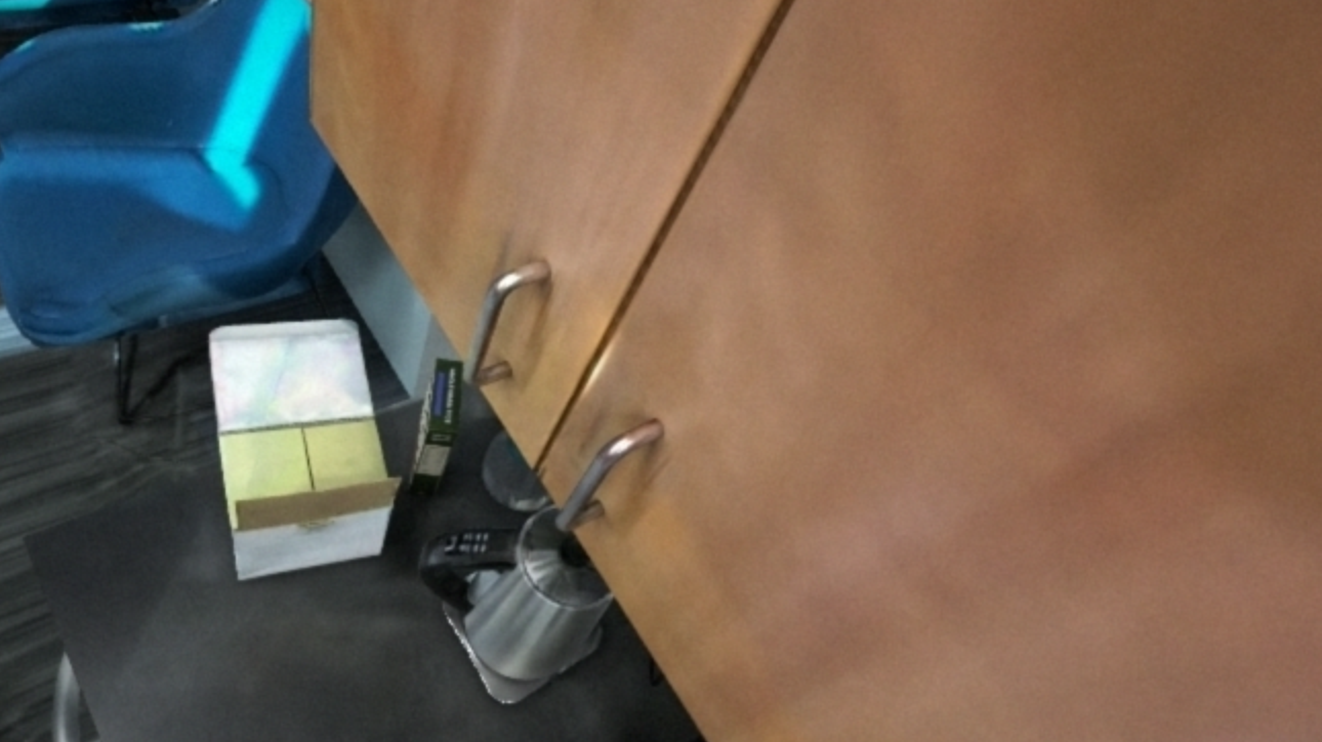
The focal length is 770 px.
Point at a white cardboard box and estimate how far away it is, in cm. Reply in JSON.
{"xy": [308, 431], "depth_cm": 83.5}
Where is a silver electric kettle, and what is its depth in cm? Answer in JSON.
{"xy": [552, 603], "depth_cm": 75.7}
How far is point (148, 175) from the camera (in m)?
1.701
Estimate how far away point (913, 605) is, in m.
0.298
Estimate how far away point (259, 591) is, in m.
0.885
